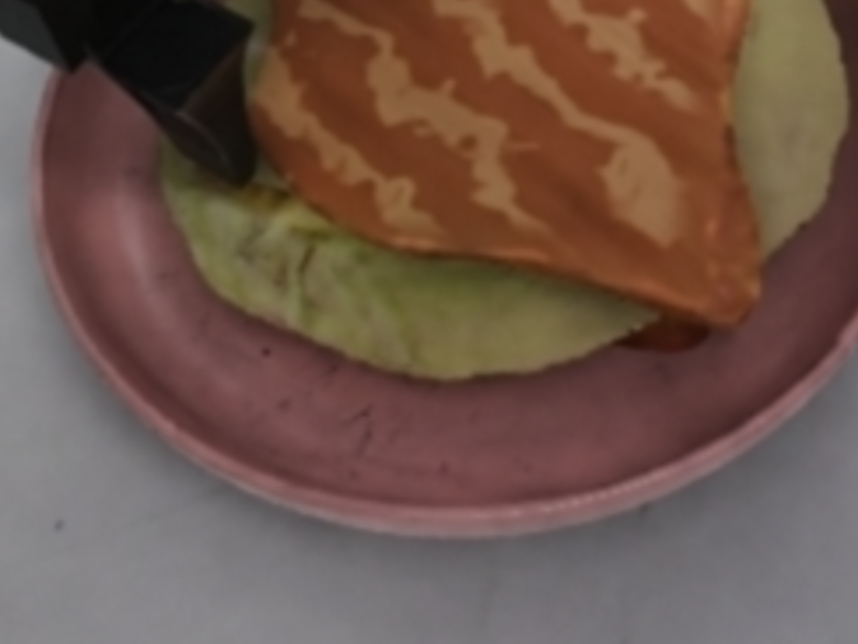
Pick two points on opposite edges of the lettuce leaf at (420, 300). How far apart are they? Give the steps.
Physical span ≈ 10.5 cm
Endpoints: (161, 191), (566, 362)
Span in pixels = √((566 - 161)² + (362 - 191)²) = 440 px
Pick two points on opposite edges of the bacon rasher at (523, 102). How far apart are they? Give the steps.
Physical span ≈ 11.5 cm
Endpoints: (263, 63), (734, 135)
Span in pixels = √((734 - 263)² + (135 - 63)²) = 476 px
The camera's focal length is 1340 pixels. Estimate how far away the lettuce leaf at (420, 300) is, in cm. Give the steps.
Distance = focal length × physical span / span in pixels = 1340 × 10.5 / 440 = 32.0 cm
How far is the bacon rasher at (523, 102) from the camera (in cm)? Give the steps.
Distance = focal length × physical span / span in pixels = 1340 × 11.5 / 476 = 32.4 cm
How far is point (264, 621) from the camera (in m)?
0.29
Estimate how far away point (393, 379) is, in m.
0.31
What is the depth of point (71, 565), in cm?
30.6
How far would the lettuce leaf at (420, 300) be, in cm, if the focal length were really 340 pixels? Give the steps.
Distance = focal length × physical span / span in pixels = 340 × 10.5 / 440 = 8.1 cm
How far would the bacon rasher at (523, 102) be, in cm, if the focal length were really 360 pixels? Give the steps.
Distance = focal length × physical span / span in pixels = 360 × 11.5 / 476 = 8.7 cm
